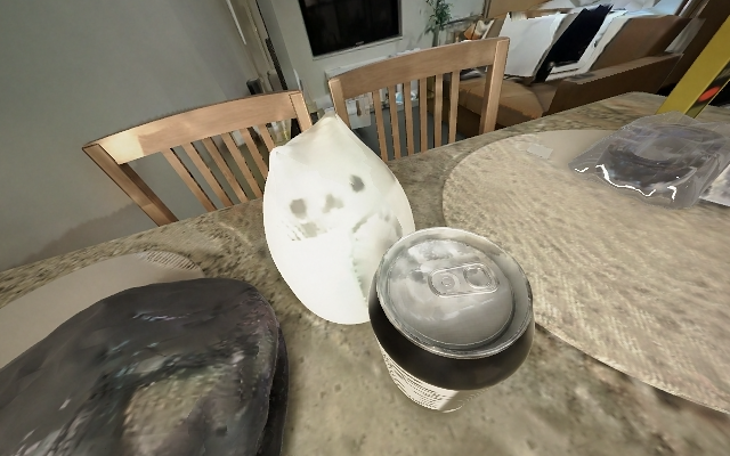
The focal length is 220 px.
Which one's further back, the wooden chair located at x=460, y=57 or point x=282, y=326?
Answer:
Farther: the wooden chair located at x=460, y=57
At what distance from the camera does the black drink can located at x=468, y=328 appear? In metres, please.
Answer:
It's roughly 0.073 metres from the lens.
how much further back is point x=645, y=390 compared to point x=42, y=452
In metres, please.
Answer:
0.038 metres farther.
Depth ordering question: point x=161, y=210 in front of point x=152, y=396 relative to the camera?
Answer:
Nope
